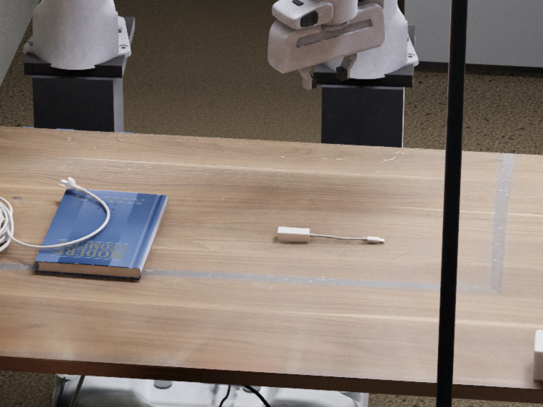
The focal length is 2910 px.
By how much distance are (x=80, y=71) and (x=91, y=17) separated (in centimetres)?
10.0

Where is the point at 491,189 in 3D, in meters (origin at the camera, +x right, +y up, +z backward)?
(0.353, 0.022, -4.661)

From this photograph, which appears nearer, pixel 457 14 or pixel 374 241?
pixel 457 14

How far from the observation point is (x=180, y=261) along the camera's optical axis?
14.597 feet

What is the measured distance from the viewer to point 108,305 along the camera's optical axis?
4.332 meters

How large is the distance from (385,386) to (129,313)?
41.7 cm

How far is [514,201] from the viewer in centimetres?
462.7

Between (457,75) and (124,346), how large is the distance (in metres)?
0.733

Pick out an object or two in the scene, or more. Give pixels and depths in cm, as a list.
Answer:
- white connector [300, 233]: 449.8 cm

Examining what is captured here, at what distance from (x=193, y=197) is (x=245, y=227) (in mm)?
129

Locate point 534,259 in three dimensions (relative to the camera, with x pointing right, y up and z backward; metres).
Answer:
(0.404, -0.085, -4.462)

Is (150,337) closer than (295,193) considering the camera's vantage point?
Yes

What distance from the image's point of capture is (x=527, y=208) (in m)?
4.606

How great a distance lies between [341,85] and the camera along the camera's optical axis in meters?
4.999

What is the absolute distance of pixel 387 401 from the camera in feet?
18.716

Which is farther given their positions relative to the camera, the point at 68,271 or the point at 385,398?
the point at 385,398

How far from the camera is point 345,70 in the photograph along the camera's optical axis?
453.3 centimetres

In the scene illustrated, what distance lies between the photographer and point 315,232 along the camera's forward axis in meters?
4.535
